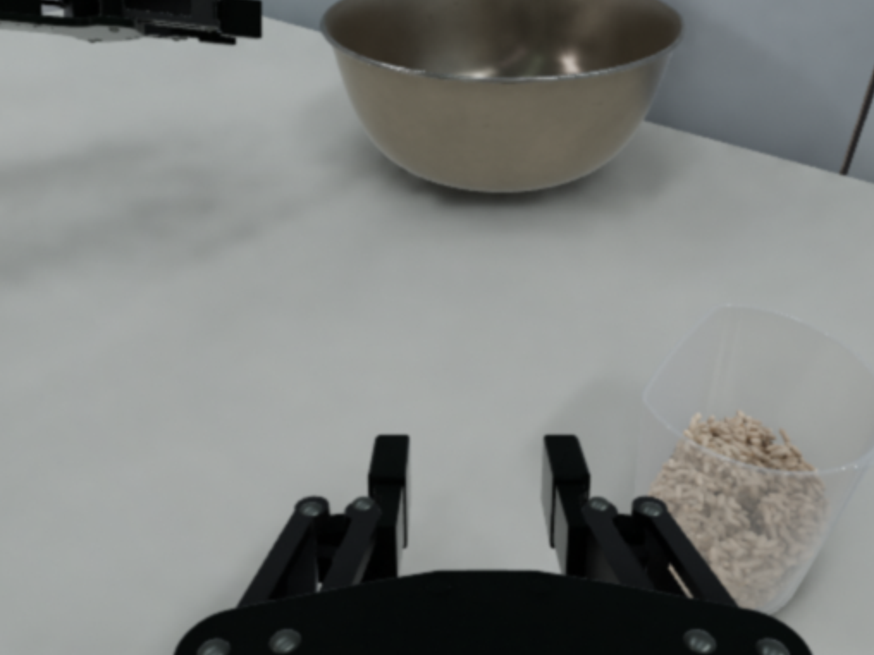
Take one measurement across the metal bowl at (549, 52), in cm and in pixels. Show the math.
Physical size: about 17.7 cm
Edges: (342, 81), (660, 81)
Size in pixels = 660 - 342 = 318 px
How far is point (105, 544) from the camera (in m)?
0.25
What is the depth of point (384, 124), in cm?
41.4
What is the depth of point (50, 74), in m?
0.63
